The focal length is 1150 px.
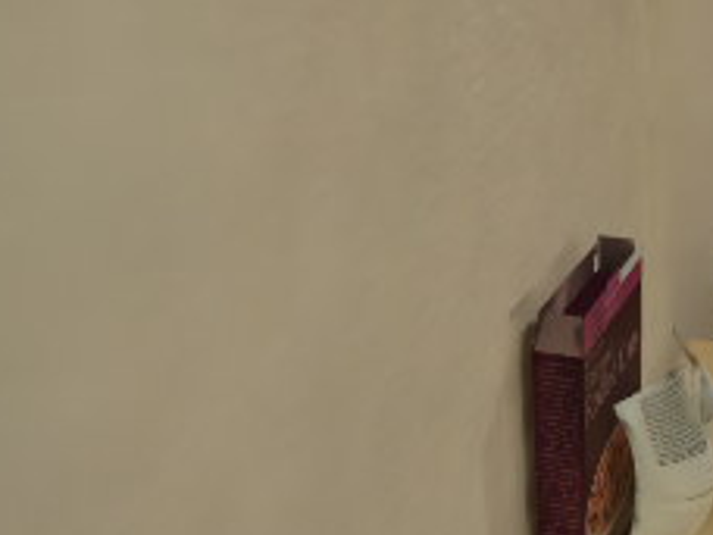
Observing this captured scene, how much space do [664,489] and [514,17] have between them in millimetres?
473

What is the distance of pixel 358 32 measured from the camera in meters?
0.710

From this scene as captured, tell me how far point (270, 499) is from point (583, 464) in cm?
43.8

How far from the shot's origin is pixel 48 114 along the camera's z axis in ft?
1.622

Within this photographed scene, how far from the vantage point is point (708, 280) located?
69.96 inches

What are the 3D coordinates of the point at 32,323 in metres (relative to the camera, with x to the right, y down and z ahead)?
(-0.132, 0.024, 0.498)

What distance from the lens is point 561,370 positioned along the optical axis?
1.002m

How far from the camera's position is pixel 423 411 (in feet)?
2.809

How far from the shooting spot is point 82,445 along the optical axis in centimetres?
53.2

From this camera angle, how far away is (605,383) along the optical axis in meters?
1.056

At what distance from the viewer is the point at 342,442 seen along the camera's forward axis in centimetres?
74.8

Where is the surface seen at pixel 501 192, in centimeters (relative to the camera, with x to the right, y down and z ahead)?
(12.1, -6.2, 94.7)

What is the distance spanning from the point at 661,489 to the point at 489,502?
191 mm
